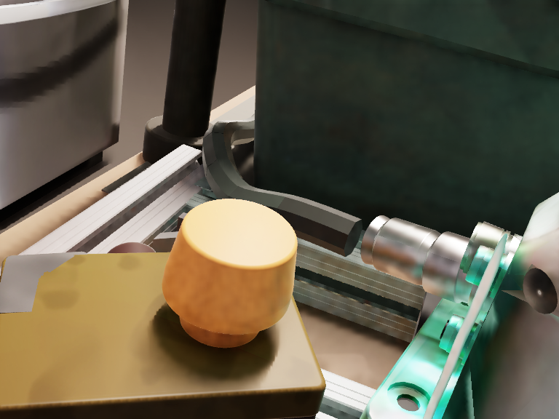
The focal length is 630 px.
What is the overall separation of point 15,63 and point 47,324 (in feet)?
4.71

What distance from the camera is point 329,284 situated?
355mm

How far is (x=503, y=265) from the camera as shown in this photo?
20.3 cm

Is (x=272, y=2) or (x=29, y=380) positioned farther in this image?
(x=272, y=2)

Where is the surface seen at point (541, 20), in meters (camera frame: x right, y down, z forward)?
(0.130, -0.094, 0.313)

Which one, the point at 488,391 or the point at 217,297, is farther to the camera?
the point at 217,297

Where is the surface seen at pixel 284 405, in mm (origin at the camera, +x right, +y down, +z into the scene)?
(2, 64, 205)

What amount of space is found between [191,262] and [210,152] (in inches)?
7.24

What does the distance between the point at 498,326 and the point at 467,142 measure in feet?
0.66

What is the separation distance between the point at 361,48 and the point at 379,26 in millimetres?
16

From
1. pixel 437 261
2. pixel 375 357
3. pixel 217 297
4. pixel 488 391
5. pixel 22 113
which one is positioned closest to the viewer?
pixel 488 391

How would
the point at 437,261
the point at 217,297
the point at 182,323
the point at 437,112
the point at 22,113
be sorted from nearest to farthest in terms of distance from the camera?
1. the point at 217,297
2. the point at 182,323
3. the point at 437,261
4. the point at 437,112
5. the point at 22,113

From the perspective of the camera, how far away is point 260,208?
0.22 metres

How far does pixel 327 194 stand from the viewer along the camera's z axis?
39.7 cm

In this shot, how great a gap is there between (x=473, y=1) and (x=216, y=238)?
0.661 feet

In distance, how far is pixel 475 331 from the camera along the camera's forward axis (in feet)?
0.72

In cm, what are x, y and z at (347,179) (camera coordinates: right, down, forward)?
(4.2, -1.8, 38.7)

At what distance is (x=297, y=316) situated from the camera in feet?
0.77

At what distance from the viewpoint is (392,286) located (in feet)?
1.09

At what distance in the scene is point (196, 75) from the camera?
0.45 meters

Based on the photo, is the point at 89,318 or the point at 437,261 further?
the point at 437,261

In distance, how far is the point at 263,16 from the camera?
36.2 cm

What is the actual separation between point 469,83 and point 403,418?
19.5 cm
